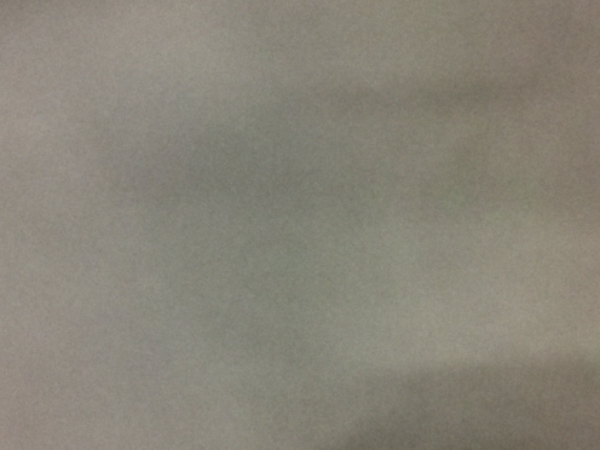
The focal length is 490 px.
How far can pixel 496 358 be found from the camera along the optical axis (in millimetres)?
90

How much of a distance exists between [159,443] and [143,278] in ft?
0.120

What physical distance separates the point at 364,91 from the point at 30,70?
0.159 ft

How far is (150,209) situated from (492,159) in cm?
5.6

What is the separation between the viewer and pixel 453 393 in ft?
0.304

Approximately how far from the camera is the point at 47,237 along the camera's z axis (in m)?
0.086

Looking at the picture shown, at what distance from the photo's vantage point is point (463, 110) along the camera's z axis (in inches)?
2.95

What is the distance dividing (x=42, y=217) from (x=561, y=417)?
10.3 centimetres

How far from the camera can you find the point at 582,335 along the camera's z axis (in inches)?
3.42

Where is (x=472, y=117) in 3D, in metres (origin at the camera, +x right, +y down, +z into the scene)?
(0.027, -0.017, 0.075)

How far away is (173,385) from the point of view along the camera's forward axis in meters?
0.095

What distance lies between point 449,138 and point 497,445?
0.214 ft

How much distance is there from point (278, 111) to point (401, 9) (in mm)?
23

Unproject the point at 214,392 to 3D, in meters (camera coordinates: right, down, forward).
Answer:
(-0.016, 0.032, 0.095)

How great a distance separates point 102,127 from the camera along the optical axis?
7.9cm

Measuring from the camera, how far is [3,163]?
0.082m

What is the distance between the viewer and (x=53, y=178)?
0.083 metres

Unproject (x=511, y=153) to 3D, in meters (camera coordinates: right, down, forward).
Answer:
(0.034, -0.011, 0.077)
